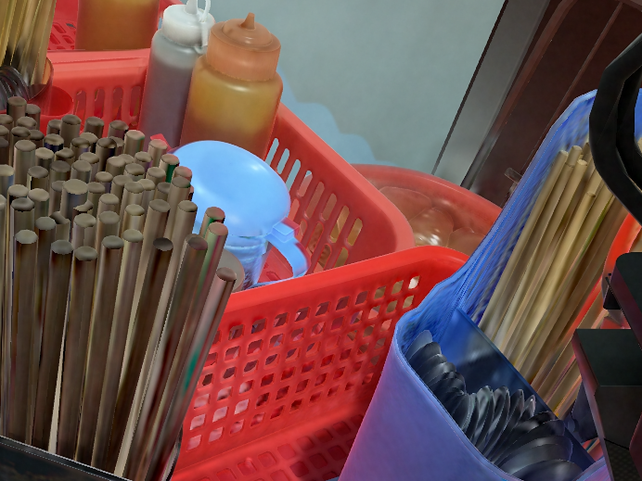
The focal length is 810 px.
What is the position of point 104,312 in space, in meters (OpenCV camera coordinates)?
(-0.059, 0.020, 0.220)

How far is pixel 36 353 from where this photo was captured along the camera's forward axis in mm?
235

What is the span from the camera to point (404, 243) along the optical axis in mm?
551

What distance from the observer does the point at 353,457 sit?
1.381 feet

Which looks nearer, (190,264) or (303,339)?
(190,264)

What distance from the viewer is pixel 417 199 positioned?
1.087 meters

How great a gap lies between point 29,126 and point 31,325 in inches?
2.38

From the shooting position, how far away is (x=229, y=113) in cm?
58.7

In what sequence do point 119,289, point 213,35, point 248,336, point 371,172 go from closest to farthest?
point 119,289, point 248,336, point 213,35, point 371,172

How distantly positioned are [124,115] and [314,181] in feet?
0.583

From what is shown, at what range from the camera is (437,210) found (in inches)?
43.25

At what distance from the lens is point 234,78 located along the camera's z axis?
580 mm

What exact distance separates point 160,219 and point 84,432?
0.074 metres

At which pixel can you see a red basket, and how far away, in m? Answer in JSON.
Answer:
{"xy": [329, 168], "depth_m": 0.618}

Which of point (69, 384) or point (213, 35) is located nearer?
point (69, 384)

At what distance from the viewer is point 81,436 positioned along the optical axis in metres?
0.249

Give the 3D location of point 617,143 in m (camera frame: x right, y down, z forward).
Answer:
(0.045, -0.015, 0.128)

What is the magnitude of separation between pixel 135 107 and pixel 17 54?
0.858 ft
